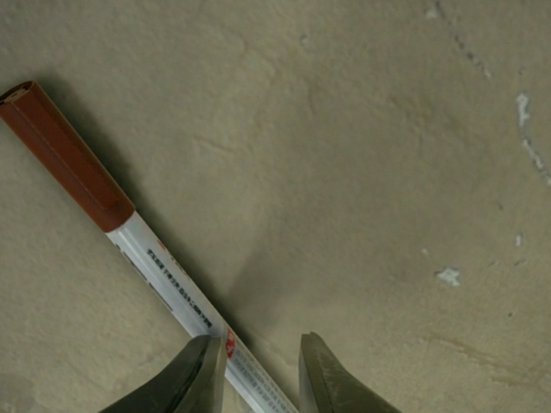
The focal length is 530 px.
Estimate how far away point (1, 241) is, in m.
0.151
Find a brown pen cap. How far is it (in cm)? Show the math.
Position in the image: (87, 176)
Opposite edges: (10, 89), (118, 226)
Apparent size = √((118 - 10)² + (226 - 89)²) = 174 px
True size ≈ 4.2 cm
Depth = focal length · true size / apparent size = 530 · 4.2 / 174 = 12.8 cm
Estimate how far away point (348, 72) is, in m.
0.135
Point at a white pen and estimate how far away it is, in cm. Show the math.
Position in the image: (193, 314)
Opposite edges: (189, 333), (216, 310)
Apparent size = √((216 - 189)² + (333 - 310)²) = 35 px
True size ≈ 1.0 cm
Depth = focal length · true size / apparent size = 530 · 1.0 / 35 = 15.1 cm
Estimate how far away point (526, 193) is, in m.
0.152
